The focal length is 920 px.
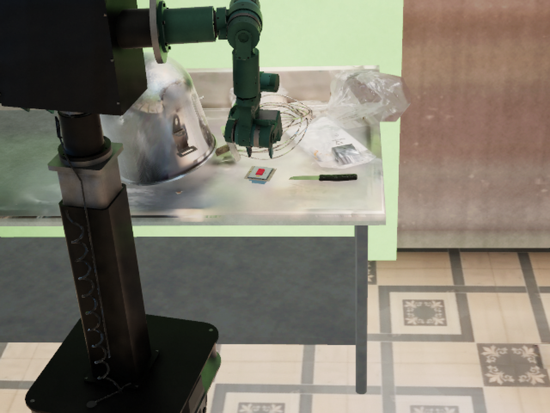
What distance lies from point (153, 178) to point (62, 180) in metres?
0.544

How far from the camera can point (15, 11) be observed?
2.092 m

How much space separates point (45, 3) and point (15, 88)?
0.246m

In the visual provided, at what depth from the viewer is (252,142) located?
2350mm

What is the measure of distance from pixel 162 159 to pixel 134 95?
0.618 metres

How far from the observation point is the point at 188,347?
109.96 inches

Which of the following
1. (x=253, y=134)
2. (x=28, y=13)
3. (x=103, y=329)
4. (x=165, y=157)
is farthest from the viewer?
(x=165, y=157)

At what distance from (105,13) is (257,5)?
1.154 feet

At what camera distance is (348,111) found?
314.9 cm

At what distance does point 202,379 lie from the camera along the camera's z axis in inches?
111.14

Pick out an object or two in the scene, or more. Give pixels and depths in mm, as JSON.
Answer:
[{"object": "black handled knife", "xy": [351, 178], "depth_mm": 2841}, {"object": "plastic parts bag", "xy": [330, 142], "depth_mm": 3043}, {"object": "crumpled clear plastic bag", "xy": [346, 108], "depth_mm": 3155}]

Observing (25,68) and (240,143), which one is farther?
(240,143)

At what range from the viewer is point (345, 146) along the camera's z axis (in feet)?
9.739

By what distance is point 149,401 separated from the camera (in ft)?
8.524

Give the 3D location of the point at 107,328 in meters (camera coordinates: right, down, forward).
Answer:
(-0.466, 0.339, 2.556)

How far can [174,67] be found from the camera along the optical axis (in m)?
2.808

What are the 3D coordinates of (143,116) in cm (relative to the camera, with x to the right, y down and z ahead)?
(-39.3, -26.9, 274.9)

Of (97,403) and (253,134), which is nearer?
(253,134)
